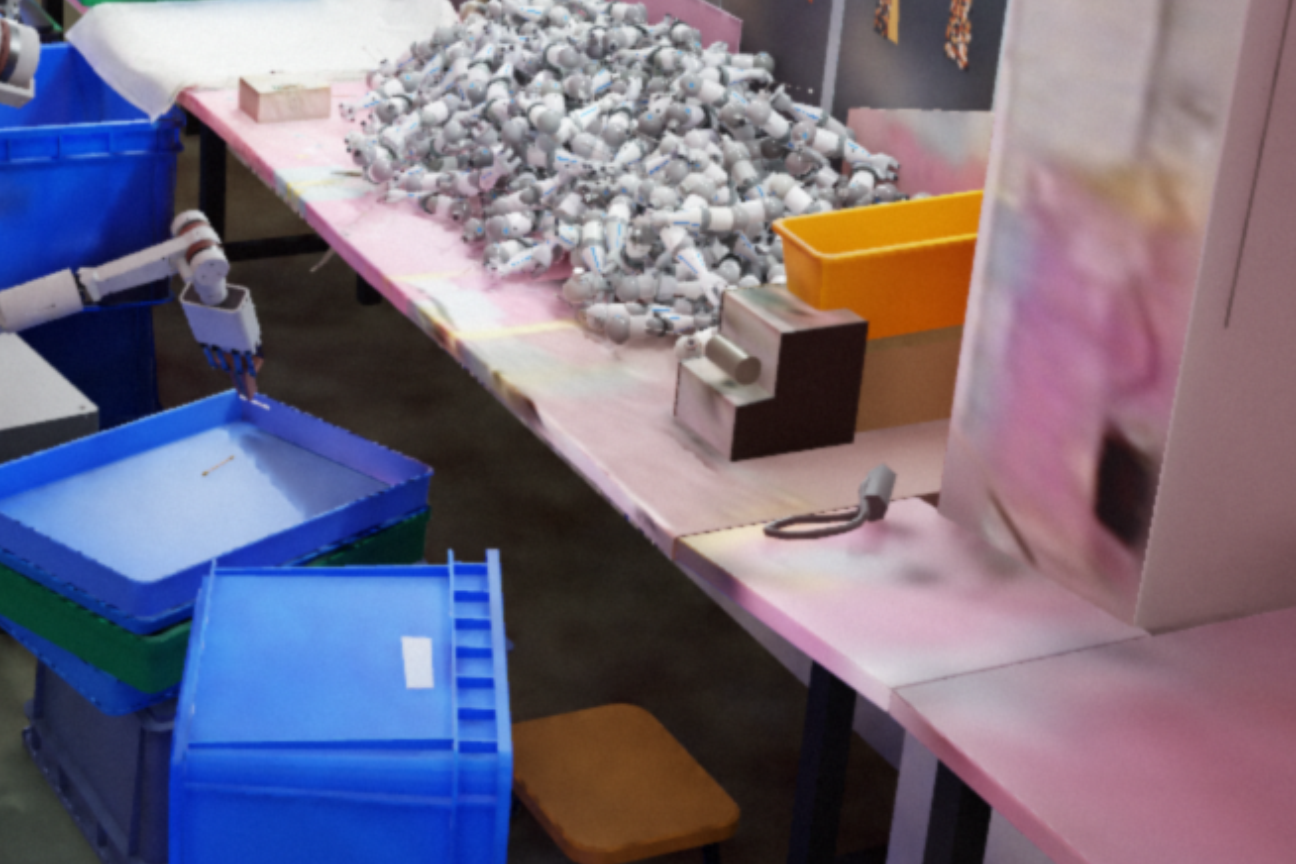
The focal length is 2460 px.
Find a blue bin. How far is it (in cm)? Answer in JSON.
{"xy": [318, 482], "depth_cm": 332.6}
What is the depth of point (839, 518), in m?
2.634
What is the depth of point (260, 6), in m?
4.447
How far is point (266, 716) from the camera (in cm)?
255.2
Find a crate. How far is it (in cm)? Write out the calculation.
Pixel: (409, 732)
Edge pixels: (174, 746), (511, 746)
Size in pixels = 511 - 174 = 337 px
Physical size ~ 34.0 cm
Depth = focal length * physical size / size in pixels = 2460 * 34.0 / 337 = 248.2 cm
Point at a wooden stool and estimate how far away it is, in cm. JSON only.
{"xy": [589, 781], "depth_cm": 312.6}
